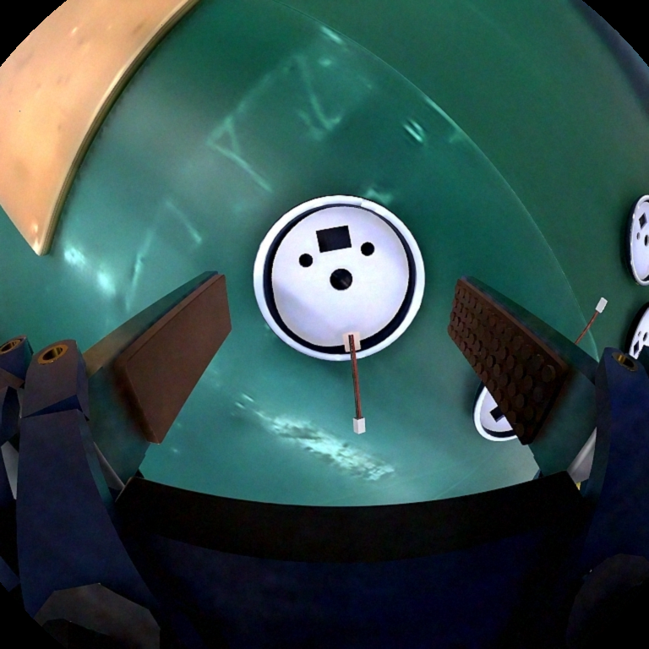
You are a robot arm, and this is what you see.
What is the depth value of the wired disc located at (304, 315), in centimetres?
11.3 cm

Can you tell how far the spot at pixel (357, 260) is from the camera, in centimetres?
10.6 cm

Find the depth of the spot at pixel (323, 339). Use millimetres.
117 mm

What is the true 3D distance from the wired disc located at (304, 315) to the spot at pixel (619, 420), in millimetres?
105 mm

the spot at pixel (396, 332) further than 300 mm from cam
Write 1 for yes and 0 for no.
0

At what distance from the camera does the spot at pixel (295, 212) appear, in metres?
0.097 m

